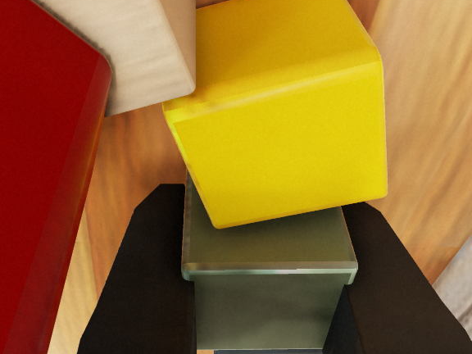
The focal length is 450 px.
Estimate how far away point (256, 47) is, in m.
0.064
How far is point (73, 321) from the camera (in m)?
0.153
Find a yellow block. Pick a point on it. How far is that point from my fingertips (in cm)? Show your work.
Where the fingertips would meet: at (254, 222), depth ≈ 9.9 cm
Yellow block: at (298, 108), depth ≈ 6.0 cm
Forward = object depth - fingertip depth = 6.0 - 9.9 = -3.9 cm
Right of the fingertips ≈ 0.2 cm
Down from the fingertips ≈ -2.5 cm
Total distance = √(forward² + right² + down²) = √((-3.9)² + 0.2² + (-2.5)²) = 4.6 cm
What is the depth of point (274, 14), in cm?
7.0
